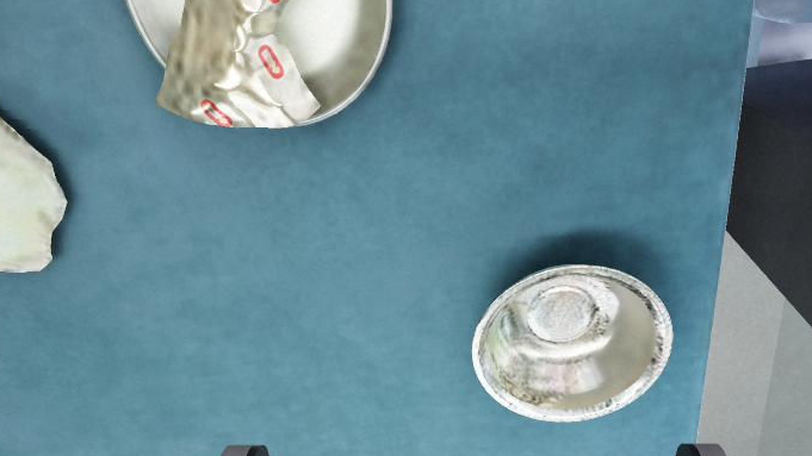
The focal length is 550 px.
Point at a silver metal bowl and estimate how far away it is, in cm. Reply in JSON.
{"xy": [601, 329], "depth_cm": 40.3}
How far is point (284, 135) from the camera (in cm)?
33.2
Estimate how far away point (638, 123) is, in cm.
32.7
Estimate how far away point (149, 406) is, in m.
0.45
